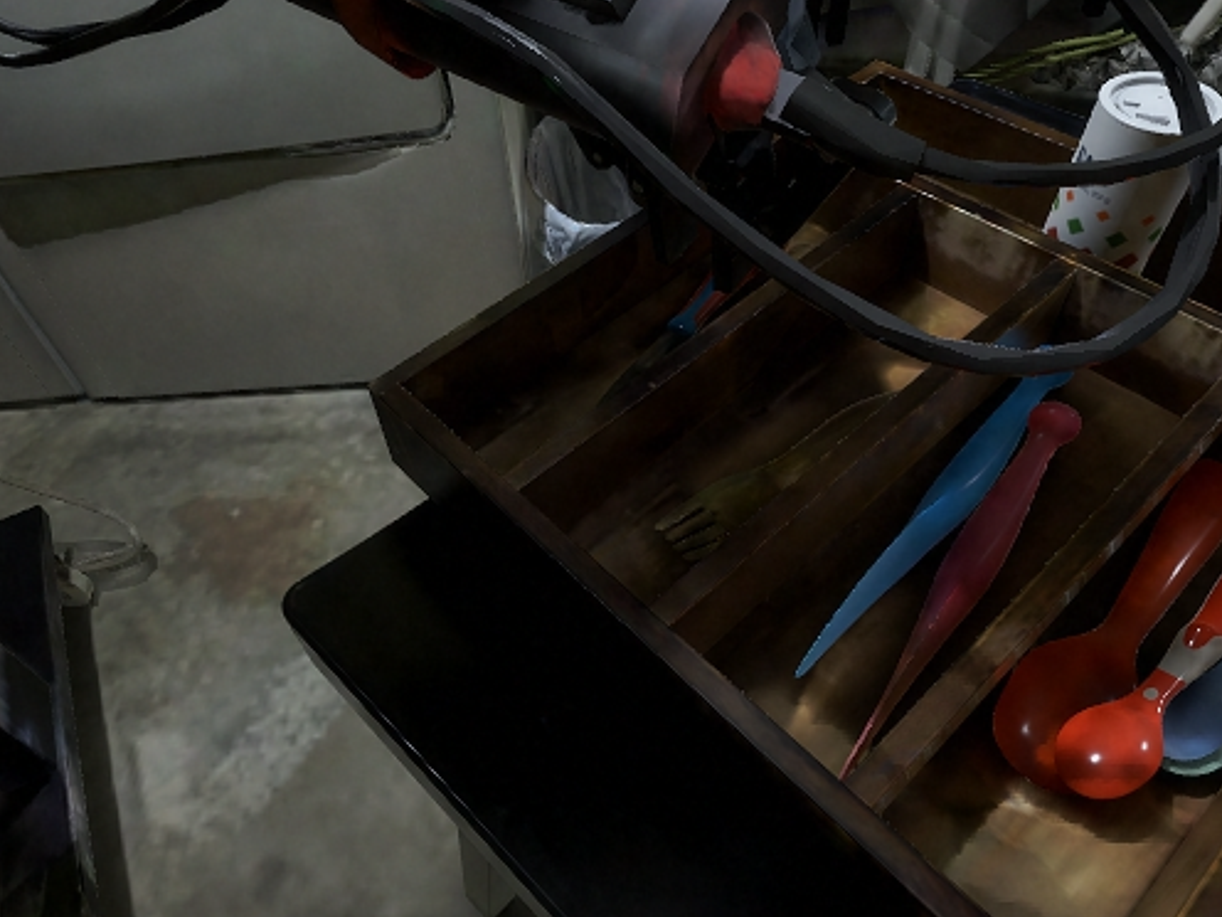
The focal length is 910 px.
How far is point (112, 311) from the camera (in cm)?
123.2
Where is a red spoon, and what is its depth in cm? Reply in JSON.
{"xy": [1196, 518], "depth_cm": 30.9}
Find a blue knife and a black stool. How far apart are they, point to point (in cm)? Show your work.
Blue knife: at (976, 457), depth ≈ 33.3 cm
Black stool: at (570, 790), depth ≈ 28.0 cm
Gap in the image plane ≈ 18.0 cm
Depth gap = 33.3 − 28.0 = 5.3 cm
Total distance = √(gap in the image plane² + depth gap²) = √(18.0² + 5.3²) = 18.8 cm
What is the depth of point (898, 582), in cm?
31.6
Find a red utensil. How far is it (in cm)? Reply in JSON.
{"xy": [952, 582], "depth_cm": 29.6}
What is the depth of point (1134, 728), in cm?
25.6
